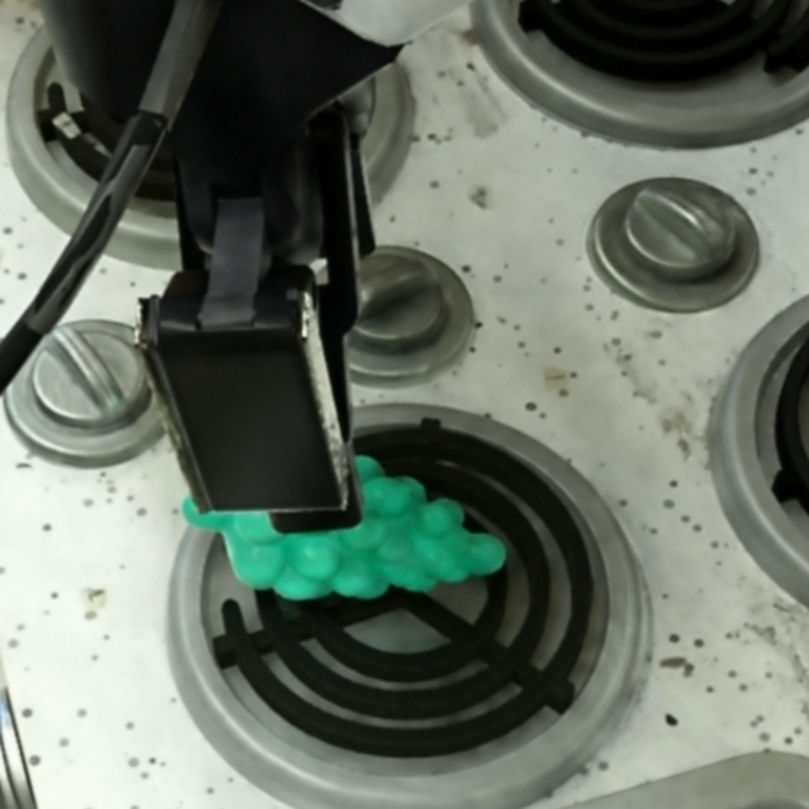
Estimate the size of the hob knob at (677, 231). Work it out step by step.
Real span ≈ 3.5 cm
Edge pixels: (623, 221), (733, 243)
Span in the image = √((733 - 623)² + (243 - 221)²) = 112 px
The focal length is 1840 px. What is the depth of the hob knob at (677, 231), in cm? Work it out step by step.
Depth = focal length · real span / span in the image = 1840 · 3.5 / 112 = 57.5 cm
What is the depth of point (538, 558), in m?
0.51
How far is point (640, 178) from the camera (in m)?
0.60
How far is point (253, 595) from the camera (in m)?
0.52
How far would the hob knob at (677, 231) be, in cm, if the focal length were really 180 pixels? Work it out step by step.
Depth = focal length · real span / span in the image = 180 · 3.5 / 112 = 5.6 cm
